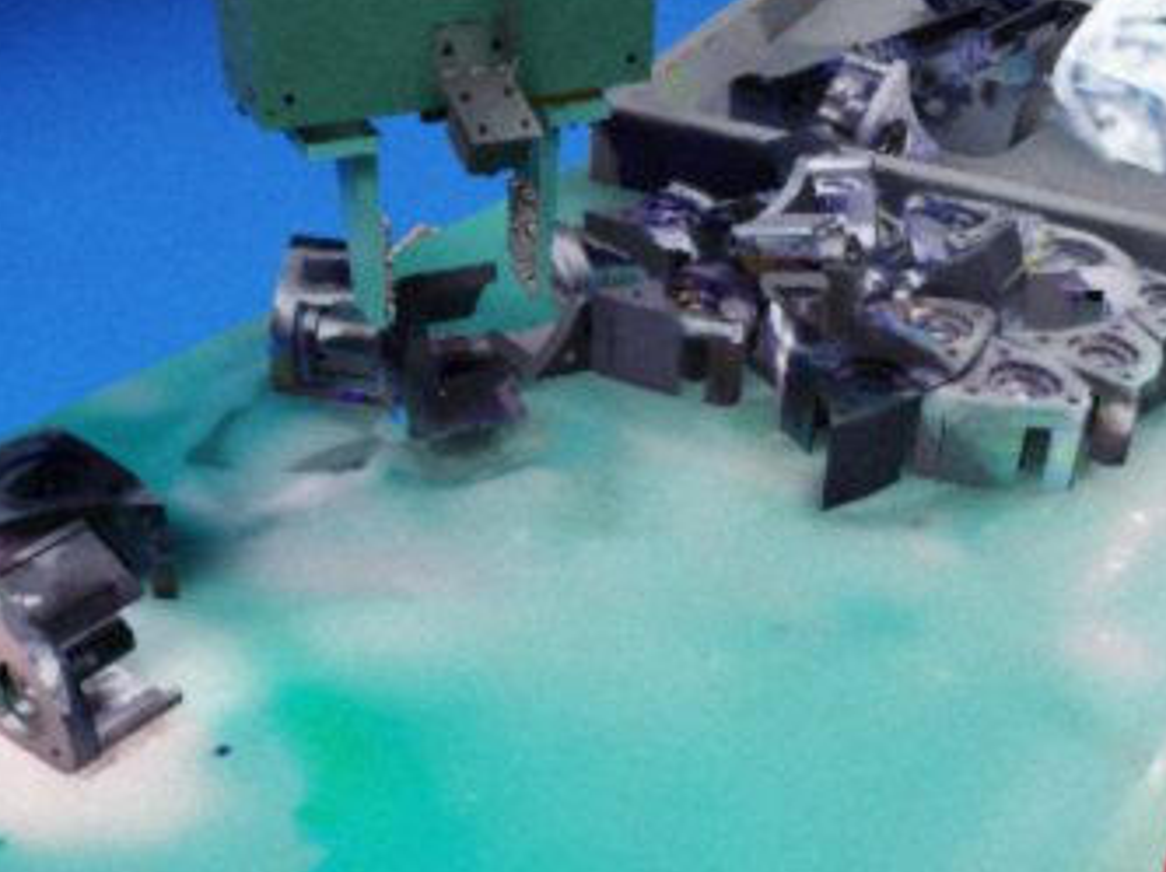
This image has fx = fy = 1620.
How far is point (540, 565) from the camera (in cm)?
60.1
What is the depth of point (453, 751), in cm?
51.7
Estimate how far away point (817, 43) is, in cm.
109.0
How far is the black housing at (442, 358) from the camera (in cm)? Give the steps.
Real span ≈ 6.2 cm
Endpoints: (424, 273), (457, 429)
Span in the image = √((457 − 424)² + (429 − 273)²) = 159 px
Depth = focal length × real span ÷ span in the image = 1620 × 6.2 ÷ 159 = 63.2 cm
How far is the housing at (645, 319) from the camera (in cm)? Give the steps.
Real span ≈ 6.9 cm
Endpoints: (592, 311), (744, 336)
Span in the image = √((744 − 592)² + (336 − 311)²) = 154 px
Depth = focal length × real span ÷ span in the image = 1620 × 6.9 ÷ 154 = 72.6 cm
